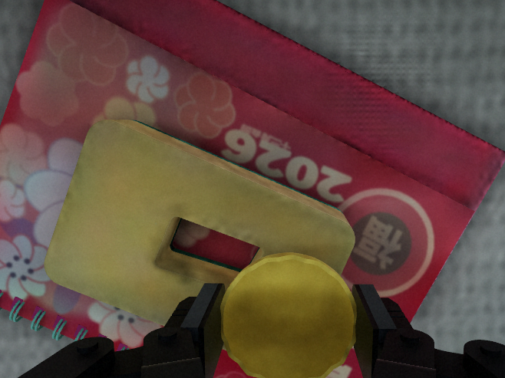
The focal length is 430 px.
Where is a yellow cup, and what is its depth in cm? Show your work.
Position in the image: (305, 313)
Edges: (221, 319), (356, 319)
Span in pixels = 356 - 221 = 135 px
Real span: about 4.7 cm
Distance from the camera = focal length * real span / span in pixels = 430 * 4.7 / 135 = 15.0 cm
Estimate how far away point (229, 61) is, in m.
0.189
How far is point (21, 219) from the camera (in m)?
0.197
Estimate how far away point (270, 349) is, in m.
0.162
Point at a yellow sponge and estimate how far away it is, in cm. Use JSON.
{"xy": [94, 252], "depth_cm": 17.0}
